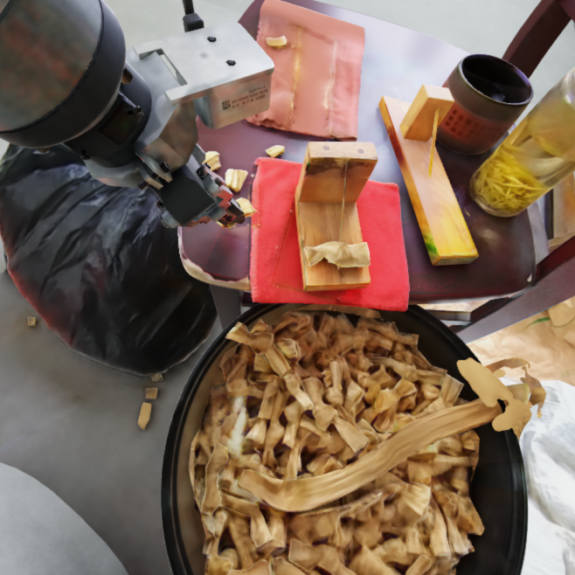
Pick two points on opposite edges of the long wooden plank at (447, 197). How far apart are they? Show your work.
Real span ≈ 18.9 cm
Edge pixels: (414, 98), (469, 262)
Apparent span = √((469 − 414)² + (262 − 98)²) = 173 px
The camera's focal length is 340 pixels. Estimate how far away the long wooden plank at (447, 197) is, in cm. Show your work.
Distance = focal length × real span ÷ apparent span = 340 × 18.9 ÷ 173 = 37.1 cm
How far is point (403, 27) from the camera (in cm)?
53.6
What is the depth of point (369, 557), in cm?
31.5
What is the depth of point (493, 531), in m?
0.316
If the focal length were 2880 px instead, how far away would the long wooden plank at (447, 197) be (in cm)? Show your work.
Distance = focal length × real span ÷ apparent span = 2880 × 18.9 ÷ 173 = 314.6 cm
